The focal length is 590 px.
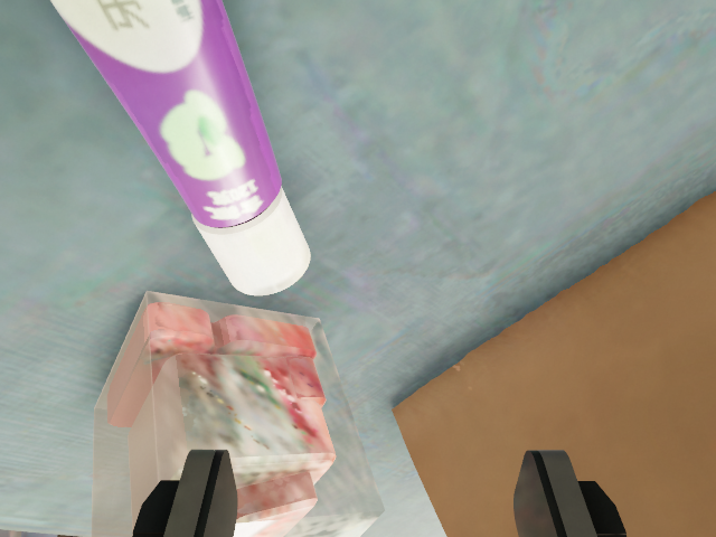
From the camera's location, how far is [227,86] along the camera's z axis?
0.542ft

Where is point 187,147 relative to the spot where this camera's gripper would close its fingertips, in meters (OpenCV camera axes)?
(-0.053, -0.078, 0.053)

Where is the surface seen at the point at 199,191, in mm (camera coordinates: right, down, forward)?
(-48, -23, 179)

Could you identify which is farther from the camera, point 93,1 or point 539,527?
point 93,1

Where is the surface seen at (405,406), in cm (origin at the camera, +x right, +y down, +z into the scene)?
(2.9, 8.4, 35.5)

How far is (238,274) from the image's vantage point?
20.4cm

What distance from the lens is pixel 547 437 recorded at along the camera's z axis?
0.302 metres

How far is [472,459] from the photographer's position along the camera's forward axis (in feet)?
1.045

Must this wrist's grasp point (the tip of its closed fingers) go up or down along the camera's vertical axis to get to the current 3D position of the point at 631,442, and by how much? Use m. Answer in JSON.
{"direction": "down", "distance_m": 0.040}

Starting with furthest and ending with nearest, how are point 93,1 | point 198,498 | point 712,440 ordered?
point 712,440, point 93,1, point 198,498

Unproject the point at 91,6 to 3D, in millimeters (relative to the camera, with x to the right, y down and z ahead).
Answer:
(-67, -66, 147)

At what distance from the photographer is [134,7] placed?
0.485 ft

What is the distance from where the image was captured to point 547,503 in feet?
0.334

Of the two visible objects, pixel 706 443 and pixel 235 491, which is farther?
pixel 706 443

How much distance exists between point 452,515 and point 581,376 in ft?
0.329

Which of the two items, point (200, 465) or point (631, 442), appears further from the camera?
point (631, 442)

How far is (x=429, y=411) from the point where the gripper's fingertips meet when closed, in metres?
0.234

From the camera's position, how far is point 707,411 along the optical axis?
273 millimetres

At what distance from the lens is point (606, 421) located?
29.1 centimetres

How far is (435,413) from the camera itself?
34.1cm

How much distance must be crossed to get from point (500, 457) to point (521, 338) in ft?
0.217

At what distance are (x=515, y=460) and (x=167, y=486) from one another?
23.7 cm

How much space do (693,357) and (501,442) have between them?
104mm

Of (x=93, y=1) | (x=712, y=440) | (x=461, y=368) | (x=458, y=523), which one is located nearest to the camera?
(x=93, y=1)

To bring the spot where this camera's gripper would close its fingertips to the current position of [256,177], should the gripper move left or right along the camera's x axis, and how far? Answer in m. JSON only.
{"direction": "left", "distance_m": 0.035}

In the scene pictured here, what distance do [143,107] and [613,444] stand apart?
0.842ft

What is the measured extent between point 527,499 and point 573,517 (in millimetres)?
15
